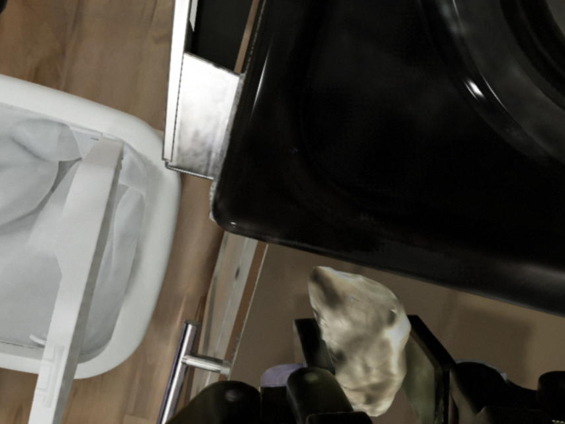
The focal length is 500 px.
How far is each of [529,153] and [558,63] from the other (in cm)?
5.6

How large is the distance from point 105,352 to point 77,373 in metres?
0.042

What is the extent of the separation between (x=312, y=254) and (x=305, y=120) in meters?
0.056

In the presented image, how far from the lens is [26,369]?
0.561 metres

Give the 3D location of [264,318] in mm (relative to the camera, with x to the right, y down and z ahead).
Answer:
(-8, 46, 219)

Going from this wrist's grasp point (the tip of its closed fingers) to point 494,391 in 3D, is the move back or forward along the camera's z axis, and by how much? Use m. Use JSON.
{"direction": "back", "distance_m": 0.053}

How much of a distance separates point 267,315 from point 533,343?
12.1cm

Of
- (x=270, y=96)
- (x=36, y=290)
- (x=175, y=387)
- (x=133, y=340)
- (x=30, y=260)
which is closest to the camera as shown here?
(x=270, y=96)

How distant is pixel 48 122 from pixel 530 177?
0.816 metres

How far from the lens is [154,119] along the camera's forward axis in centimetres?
108.3

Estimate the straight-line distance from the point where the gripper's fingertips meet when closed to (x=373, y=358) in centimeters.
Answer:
2.1

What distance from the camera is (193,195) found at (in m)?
1.118

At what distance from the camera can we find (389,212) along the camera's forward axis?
0.711 feet

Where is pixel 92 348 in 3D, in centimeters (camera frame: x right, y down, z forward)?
(-23.4, 16.7, 61.1)

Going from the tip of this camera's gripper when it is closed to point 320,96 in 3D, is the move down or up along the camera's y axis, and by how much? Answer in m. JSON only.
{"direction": "up", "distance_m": 0.091}

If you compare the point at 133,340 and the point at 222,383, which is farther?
the point at 133,340

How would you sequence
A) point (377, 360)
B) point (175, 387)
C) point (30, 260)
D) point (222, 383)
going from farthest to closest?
1. point (30, 260)
2. point (175, 387)
3. point (377, 360)
4. point (222, 383)

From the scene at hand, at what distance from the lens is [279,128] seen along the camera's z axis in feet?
0.663

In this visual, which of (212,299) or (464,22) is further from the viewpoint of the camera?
(212,299)

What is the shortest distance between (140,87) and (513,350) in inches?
38.90

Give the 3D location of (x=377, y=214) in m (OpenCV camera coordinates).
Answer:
(0.040, 0.001, 0.216)

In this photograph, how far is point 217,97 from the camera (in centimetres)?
26.4

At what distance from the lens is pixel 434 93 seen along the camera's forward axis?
0.691ft

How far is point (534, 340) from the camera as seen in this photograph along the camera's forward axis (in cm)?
23.2

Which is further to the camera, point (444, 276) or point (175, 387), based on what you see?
point (175, 387)

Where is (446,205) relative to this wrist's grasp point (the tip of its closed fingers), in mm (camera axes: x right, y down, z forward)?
(46, -47, 52)

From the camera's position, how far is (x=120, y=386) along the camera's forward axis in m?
1.177
